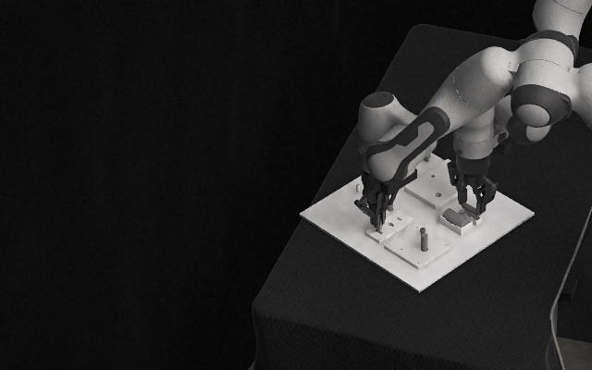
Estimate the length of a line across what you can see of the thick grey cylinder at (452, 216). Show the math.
True size ≈ 6.1 cm
Edge pixels: (444, 211), (466, 225)
Size in the image = √((466 − 444)² + (225 − 211)²) = 26 px
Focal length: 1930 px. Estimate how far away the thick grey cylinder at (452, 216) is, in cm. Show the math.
Distance from the camera = focal length × true size ÷ size in the image = 1930 × 6.1 ÷ 26 = 452.8 cm
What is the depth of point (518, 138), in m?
4.210
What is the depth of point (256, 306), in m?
4.241
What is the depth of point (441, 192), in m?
4.506
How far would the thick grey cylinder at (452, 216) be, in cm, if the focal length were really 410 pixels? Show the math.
Distance from the camera = focal length × true size ÷ size in the image = 410 × 6.1 ÷ 26 = 96.2 cm
